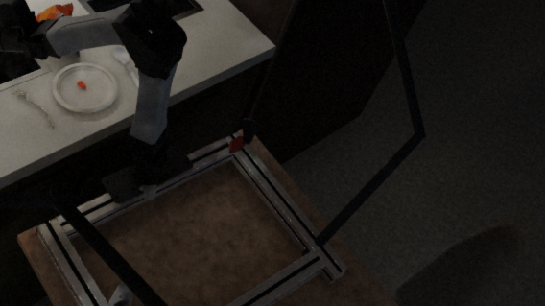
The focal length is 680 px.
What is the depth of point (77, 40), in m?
1.253
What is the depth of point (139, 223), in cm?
142.7
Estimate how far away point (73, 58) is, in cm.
163.8
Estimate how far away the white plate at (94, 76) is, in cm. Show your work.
Physical size ≈ 14.8 cm
Edges: (52, 87), (117, 87)
Size in pixels = 117 - 52 = 65 px
Distance = focal length * physical size / size in pixels = 680 * 14.8 / 65 = 154.8 cm
